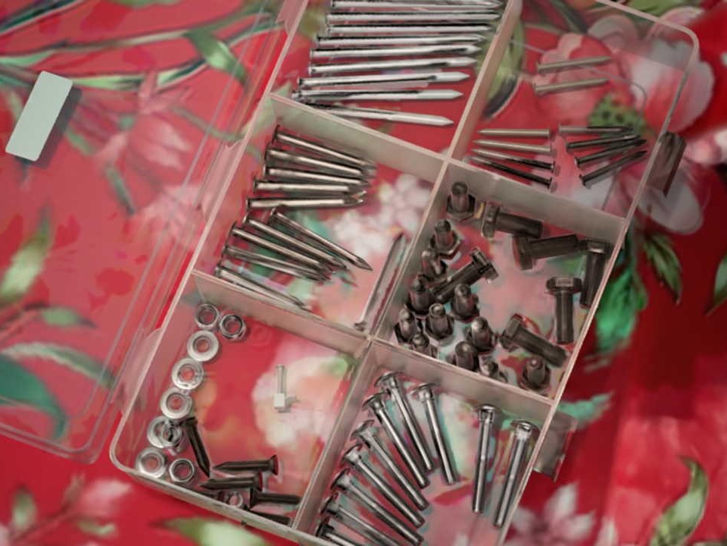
Operator: Estimate the camera's range to the metal fastener near <462, 299>.
Robot: about 1172 millimeters
Operator: distance from camera to the long silver nail near <371, 51>?
Robot: about 1226 millimeters
Operator: I need to know: is the spot at pixel <535, 412> over 2000 millimeters from the camera?
Robot: nope
Operator: Could you tell me how far apart the spot at pixel <490, 377> and the metal fastener near <462, 299> really are?
Robot: about 31 millimeters
Operator: Report the depth value at the spot at pixel <449, 374>.
Robot: about 1167 millimeters
Operator: how far between the spot at pixel <535, 412> and the spot at pixel <276, 210>
Robot: about 130 millimeters
